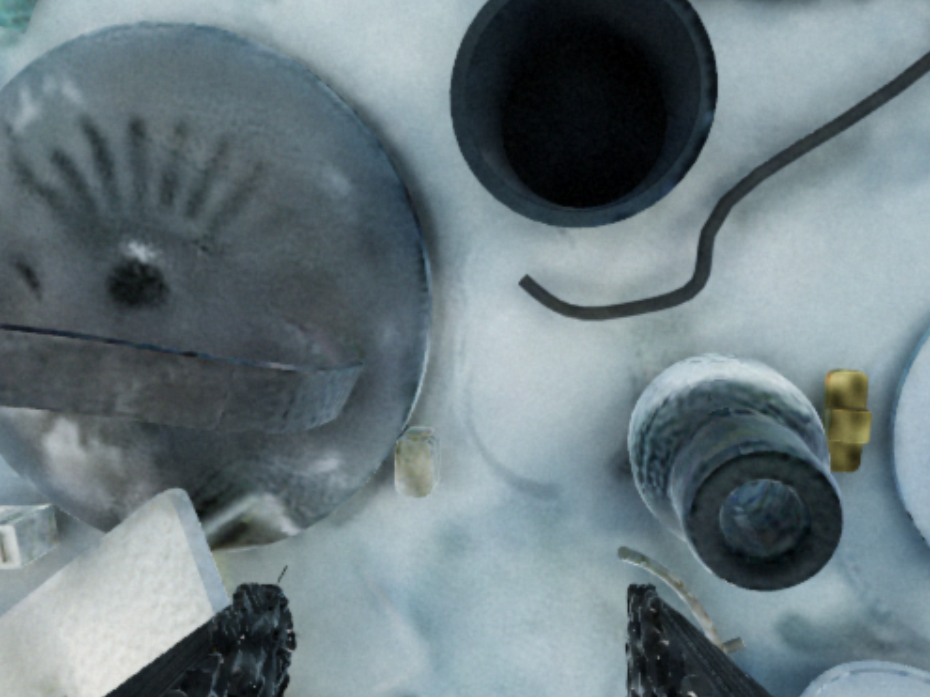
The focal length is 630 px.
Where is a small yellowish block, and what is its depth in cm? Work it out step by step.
Pixel: (418, 449)
Edges: (418, 426), (418, 497)
Size in pixels = 497 − 426 = 71 px
Real size ≈ 1.6 cm
Distance from the camera = focal length × real size / size in pixels = 630 × 1.6 / 71 = 14.2 cm
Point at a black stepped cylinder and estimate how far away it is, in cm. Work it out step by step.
Pixel: (728, 421)
Edges: (655, 378), (828, 559)
Size in pixels = √((828 − 655)² + (559 − 378)²) = 250 px
Real size ≈ 4.5 cm
Distance from the camera = focal length × real size / size in pixels = 630 × 4.5 / 250 = 11.3 cm
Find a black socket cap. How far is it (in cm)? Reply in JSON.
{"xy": [557, 123], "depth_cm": 12.4}
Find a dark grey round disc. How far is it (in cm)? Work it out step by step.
Pixel: (186, 301)
Edges: (41, 495), (218, 28)
Size in pixels = √((218 − 41)² + (495 − 28)²) = 499 px
Real size ≈ 12.0 cm
Distance from the camera = focal length × real size / size in pixels = 630 × 12.0 / 499 = 15.2 cm
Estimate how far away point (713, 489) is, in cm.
9.9
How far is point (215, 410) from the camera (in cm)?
10.7
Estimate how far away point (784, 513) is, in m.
0.107
